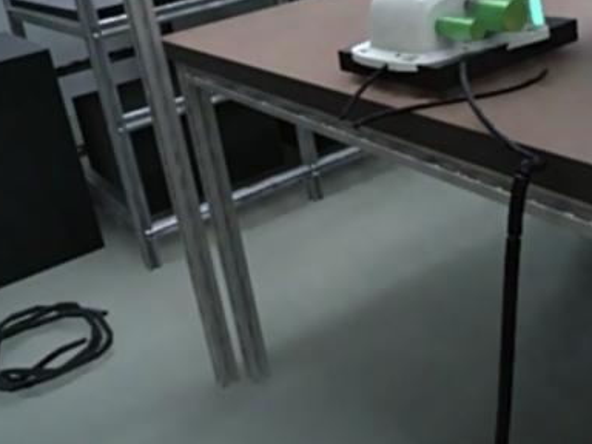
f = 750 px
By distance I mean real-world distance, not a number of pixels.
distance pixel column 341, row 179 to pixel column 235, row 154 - 1.3 ft
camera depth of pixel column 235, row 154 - 7.3 ft
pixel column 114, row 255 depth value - 7.3 ft
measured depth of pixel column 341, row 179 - 8.1 ft
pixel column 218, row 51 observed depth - 3.7 ft
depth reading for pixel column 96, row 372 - 5.6 ft
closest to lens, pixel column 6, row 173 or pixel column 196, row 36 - pixel column 196, row 36
